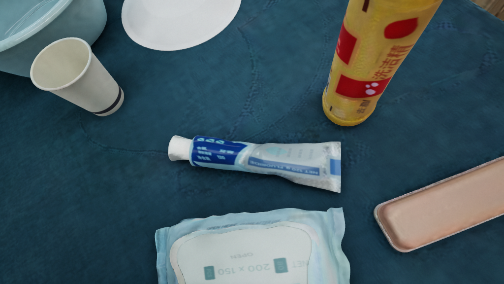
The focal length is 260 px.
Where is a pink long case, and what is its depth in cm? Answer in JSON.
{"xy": [446, 202], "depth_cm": 25.5}
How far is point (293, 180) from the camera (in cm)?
29.1
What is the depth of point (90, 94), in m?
0.32
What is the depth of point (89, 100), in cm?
32.6
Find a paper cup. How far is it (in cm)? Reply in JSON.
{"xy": [61, 73], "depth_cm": 33.7}
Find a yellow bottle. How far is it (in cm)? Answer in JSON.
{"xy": [373, 49], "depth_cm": 19.5}
